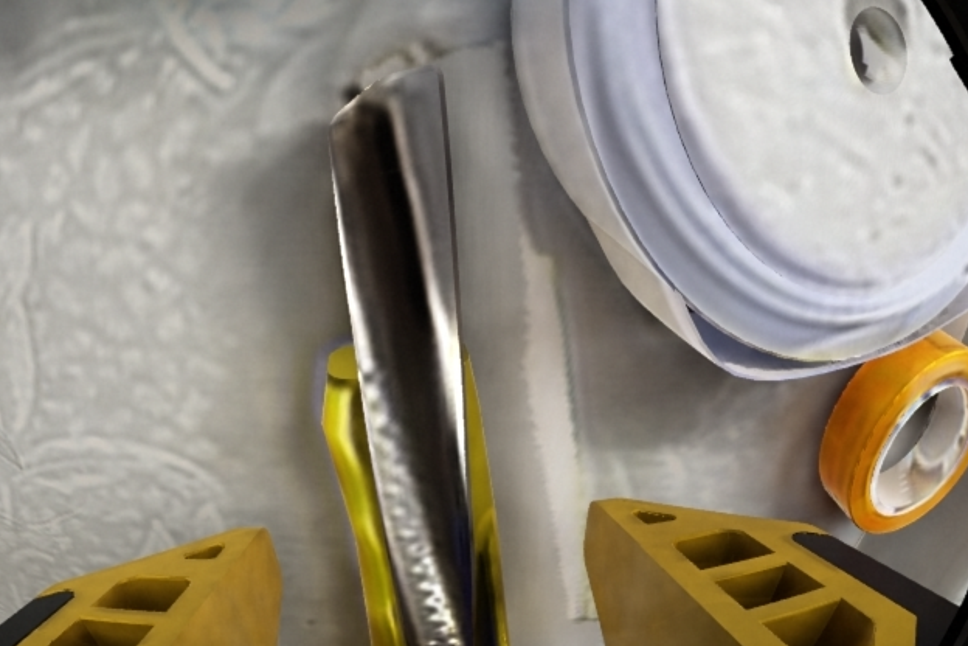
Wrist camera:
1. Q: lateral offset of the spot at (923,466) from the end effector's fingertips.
12cm to the right, more or less.
